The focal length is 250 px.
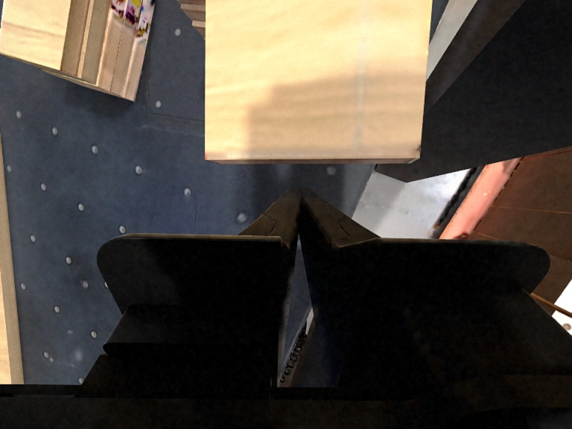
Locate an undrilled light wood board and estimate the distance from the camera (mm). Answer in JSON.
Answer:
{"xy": [100, 13], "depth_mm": 243}

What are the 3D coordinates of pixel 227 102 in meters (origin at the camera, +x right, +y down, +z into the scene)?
(-0.026, -0.049, 0.108)

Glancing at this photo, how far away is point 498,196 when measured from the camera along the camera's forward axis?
0.871 metres

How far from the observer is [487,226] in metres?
0.841

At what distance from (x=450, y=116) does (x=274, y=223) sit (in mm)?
324

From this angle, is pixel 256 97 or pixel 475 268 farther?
pixel 256 97

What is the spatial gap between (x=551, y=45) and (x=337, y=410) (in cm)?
23.5

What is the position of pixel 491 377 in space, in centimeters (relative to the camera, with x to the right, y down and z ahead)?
(2.2, 1.8, 2.7)

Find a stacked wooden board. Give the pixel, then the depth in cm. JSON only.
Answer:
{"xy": [199, 10], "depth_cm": 19.0}

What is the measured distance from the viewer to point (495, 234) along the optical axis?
2.540ft

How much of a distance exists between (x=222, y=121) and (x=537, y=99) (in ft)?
0.854

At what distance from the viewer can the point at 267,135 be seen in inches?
4.12

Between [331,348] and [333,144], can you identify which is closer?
[331,348]

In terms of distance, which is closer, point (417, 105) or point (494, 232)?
point (417, 105)

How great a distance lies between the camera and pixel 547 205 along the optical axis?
2.089 feet

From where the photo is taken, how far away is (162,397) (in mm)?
36

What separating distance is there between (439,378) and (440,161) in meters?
0.588

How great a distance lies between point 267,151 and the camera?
105 millimetres

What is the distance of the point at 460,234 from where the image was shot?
914 mm
